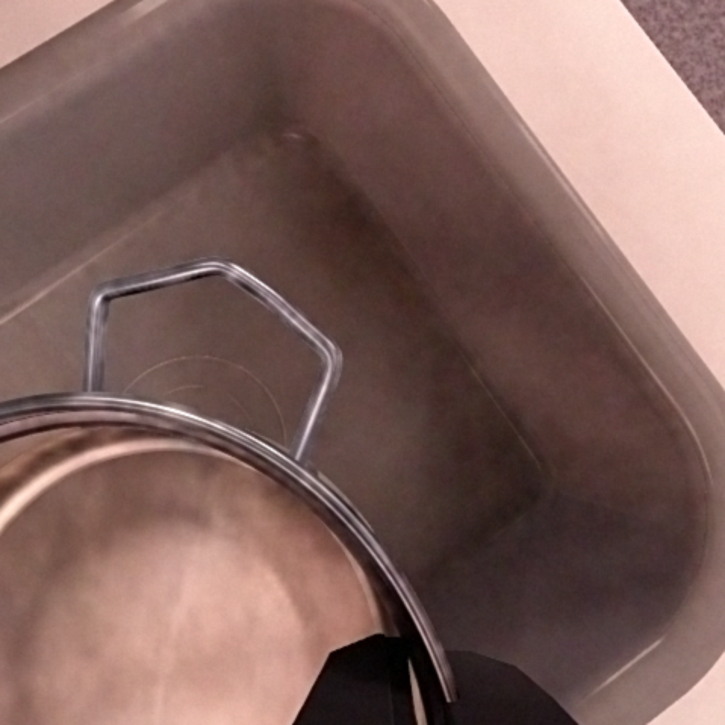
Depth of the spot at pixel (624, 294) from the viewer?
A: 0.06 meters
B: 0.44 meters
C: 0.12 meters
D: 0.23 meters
C
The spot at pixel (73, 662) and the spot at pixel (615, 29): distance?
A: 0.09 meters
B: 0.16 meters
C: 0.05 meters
B
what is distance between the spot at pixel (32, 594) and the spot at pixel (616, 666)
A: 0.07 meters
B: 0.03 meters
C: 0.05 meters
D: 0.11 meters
D
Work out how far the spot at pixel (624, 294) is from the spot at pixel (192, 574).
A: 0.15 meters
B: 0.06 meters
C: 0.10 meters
C
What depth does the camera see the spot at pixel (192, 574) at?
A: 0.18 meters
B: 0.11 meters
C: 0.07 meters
B
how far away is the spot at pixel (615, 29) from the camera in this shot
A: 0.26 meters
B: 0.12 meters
B
